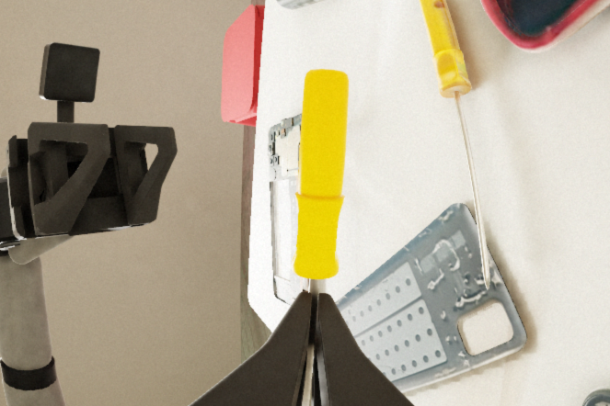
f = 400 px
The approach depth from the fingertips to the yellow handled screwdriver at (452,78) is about 8 cm.
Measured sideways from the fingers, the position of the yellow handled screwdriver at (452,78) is 6 cm to the right.
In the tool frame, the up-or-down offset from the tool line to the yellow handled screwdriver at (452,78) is 5 cm up.
